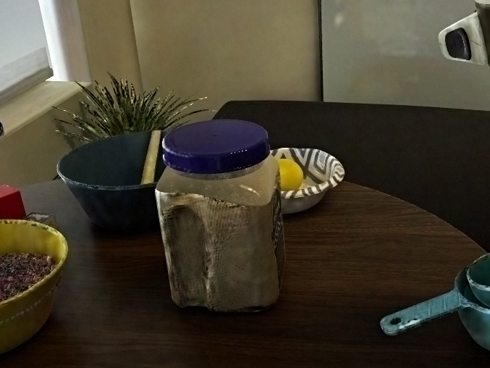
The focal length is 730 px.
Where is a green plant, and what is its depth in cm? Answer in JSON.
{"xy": [129, 112], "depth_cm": 185.5}
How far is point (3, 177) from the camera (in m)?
1.669
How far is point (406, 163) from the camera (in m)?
1.982
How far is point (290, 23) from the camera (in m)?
2.155
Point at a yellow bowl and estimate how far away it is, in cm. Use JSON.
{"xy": [3, 335], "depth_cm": 61.0}
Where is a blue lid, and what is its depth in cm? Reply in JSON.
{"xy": [185, 149], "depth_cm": 61.8}
